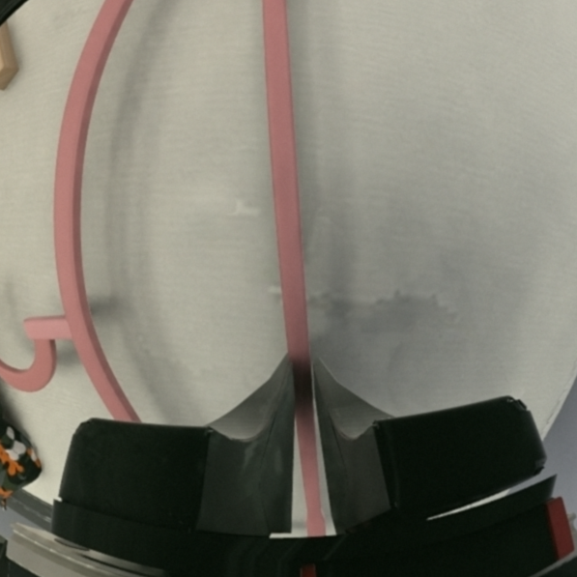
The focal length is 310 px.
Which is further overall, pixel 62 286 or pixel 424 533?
pixel 62 286

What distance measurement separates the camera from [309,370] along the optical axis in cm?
12.7

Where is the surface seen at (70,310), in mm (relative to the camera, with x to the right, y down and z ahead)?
(-104, 10, 121)

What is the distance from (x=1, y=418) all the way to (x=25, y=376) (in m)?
0.129

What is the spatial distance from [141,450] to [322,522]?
7.86 inches

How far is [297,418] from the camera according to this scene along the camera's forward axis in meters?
0.135

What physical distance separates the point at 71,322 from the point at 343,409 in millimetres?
129

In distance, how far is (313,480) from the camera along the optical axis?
0.150 m

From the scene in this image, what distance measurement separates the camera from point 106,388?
13.4 centimetres

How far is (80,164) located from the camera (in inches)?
4.16

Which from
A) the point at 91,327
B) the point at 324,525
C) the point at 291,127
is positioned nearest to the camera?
the point at 291,127

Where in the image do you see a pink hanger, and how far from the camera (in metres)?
[89,66], 0.088 metres

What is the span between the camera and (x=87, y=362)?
0.425ft

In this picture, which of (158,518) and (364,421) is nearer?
(158,518)

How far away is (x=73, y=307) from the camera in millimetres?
121

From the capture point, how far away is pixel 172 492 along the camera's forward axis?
25 mm

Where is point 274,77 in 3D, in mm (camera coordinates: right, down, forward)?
(-6, -75, 93)

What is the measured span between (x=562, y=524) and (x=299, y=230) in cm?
10.8
